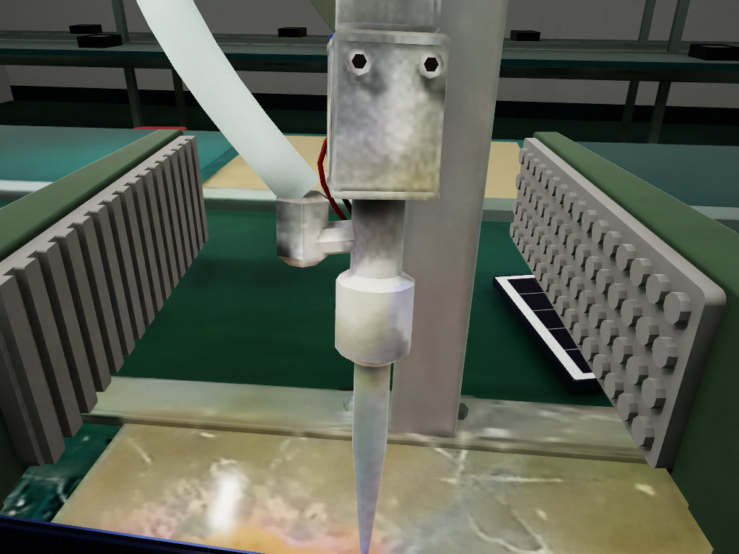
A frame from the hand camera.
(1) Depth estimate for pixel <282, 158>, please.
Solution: Approximately 6.8 inches.
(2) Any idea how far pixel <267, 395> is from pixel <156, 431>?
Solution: Approximately 2.6 inches.
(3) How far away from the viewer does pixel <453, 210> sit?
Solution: Approximately 10.2 inches.
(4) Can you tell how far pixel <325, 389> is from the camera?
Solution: Approximately 13.7 inches.
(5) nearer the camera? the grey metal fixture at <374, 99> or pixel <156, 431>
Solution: The grey metal fixture at <374, 99>.
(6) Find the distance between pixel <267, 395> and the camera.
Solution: Approximately 13.5 inches.
